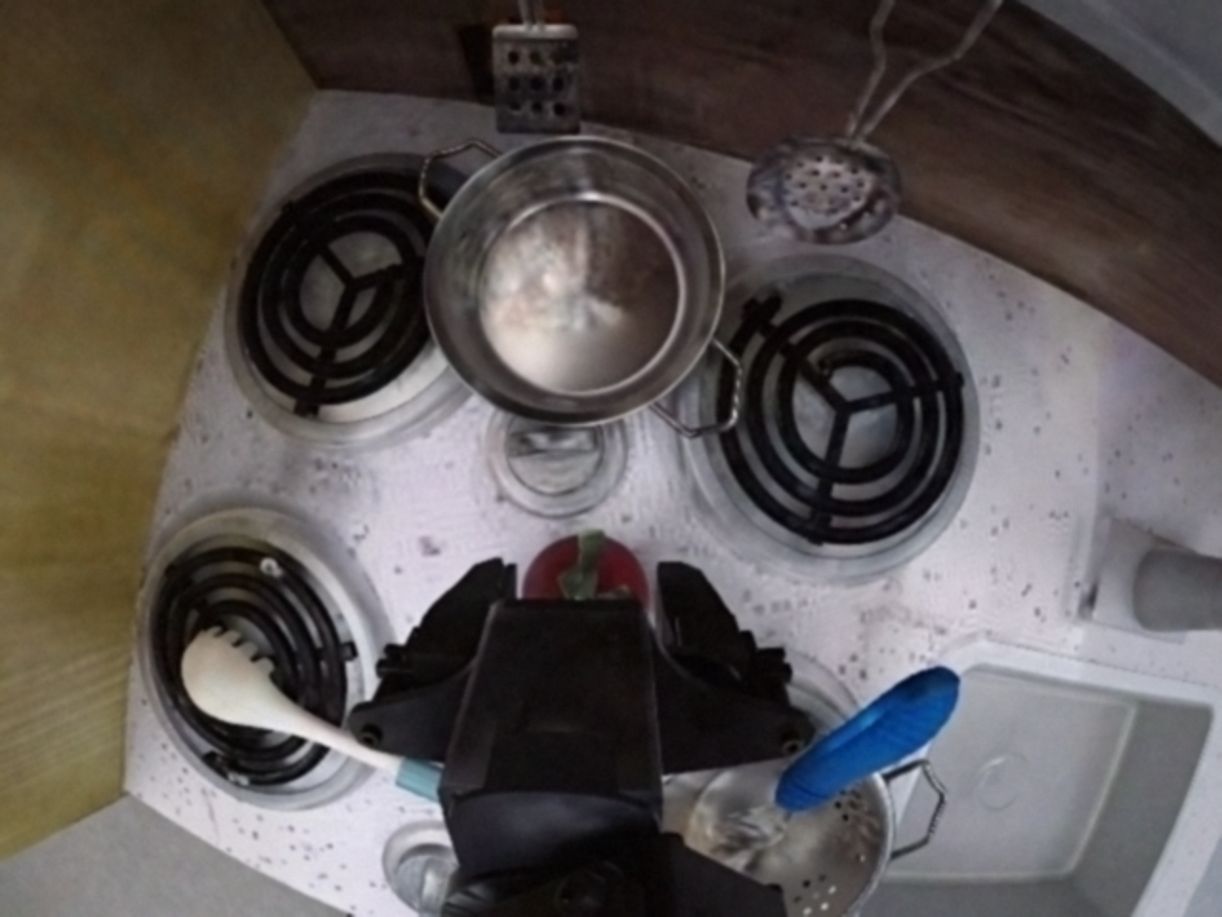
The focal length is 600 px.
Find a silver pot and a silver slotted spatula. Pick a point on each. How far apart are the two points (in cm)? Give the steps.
Silver pot: pixel (642, 277), depth ≈ 21.6 cm
Silver slotted spatula: pixel (547, 94), depth ≈ 16.1 cm
Difference in the image plane ≈ 5.5 cm
Depth difference = 21.6 - 16.1 = 5.5 cm
Distance = √(difference in the image plane² + depth difference²) = √(5.5² + 5.5²) = 7.8 cm
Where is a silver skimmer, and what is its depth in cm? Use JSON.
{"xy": [781, 209], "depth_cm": 17.1}
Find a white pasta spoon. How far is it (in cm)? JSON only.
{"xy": [205, 673], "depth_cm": 18.1}
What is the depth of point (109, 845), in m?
0.754
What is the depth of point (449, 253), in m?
0.196
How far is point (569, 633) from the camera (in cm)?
9.7
